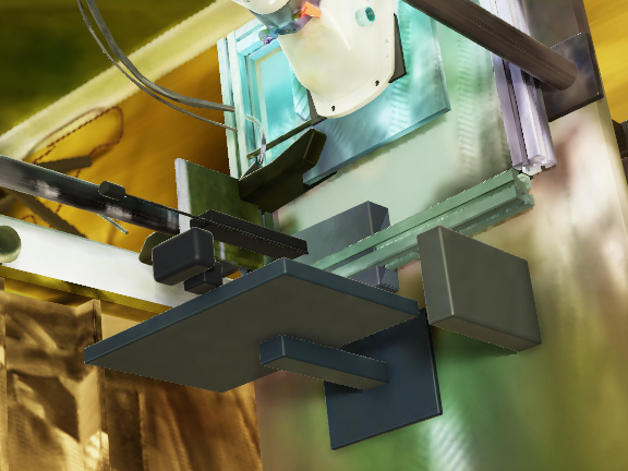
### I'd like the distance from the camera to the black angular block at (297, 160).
1.80 meters

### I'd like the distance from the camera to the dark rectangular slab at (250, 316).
1.51 meters

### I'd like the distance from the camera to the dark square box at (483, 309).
1.48 meters

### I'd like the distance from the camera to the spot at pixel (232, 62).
1.99 meters

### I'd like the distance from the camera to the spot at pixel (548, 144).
1.60 meters

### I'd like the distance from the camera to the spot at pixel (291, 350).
1.57 meters

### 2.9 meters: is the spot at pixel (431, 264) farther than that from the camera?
No

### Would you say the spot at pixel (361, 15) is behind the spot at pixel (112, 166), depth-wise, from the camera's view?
No

